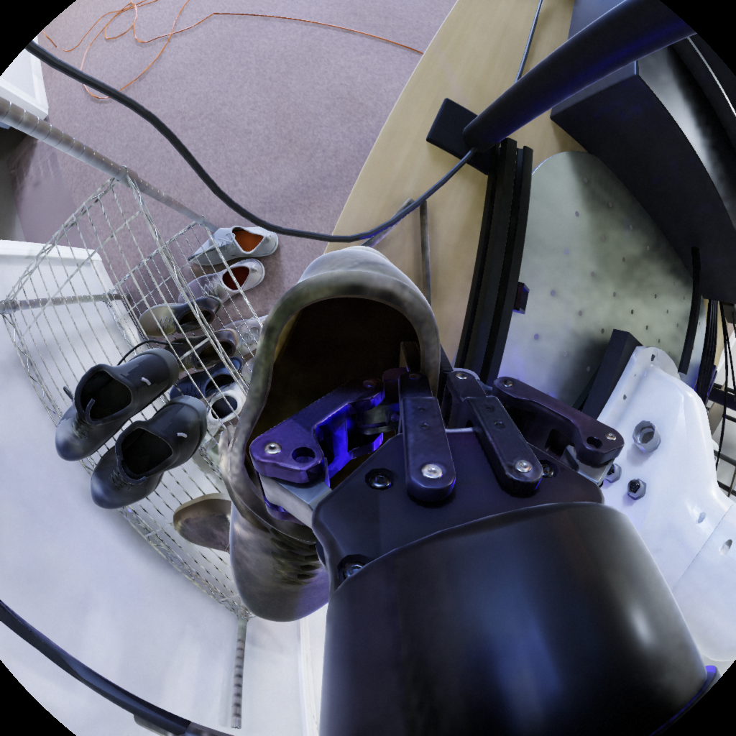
Input: Measure how far the shoe rack seen at (143, 186) and the black sneaker seen at (134, 456) are from each other.
Output: 47.2 centimeters.
Input: What distance is the shoe rack seen at (143, 186) from the camera at?
Output: 41.6 centimeters.
Input: From where this photo was taken, how far away is the black sneaker seen at (134, 456)?
Output: 42.7 centimeters.
Input: Which of these is closer to the viewer: the surface at (404, 141) or the surface at (438, 435)?
Output: The surface at (438, 435).
Input: What is the distance between the black shoe seen at (98, 392) and the surface at (438, 435), measured point to point?
Output: 54.4 centimeters.
Input: camera to the surface at (254, 182) distance pls
Output: 89.4 centimeters.
Input: The black shoe seen at (98, 392) is how far from the camera?
Output: 39.2 centimeters.
Input: How far back from the lens is the surface at (530, 84)?
Output: 10.9 centimeters.
